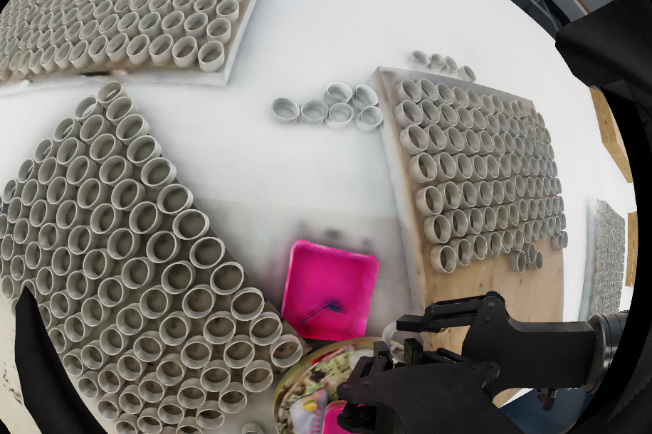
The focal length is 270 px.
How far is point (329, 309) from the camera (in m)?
0.310
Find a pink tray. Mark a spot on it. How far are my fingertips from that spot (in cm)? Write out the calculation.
Where the fingertips would meet: pixel (393, 350), depth ≈ 18.4 cm
Pink tray: pixel (305, 284), depth ≈ 30.4 cm
Forward = object depth − fingertip depth = 30.4 − 18.4 = 12.0 cm
Right of the fingertips ≈ -7.5 cm
Down from the fingertips ≈ -2.6 cm
Distance = √(forward² + right² + down²) = √(12.0² + (-7.5)² + (-2.6)²) = 14.4 cm
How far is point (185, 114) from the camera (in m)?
0.274
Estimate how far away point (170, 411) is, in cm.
21.7
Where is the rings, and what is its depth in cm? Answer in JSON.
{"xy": [513, 123], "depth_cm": 37.0}
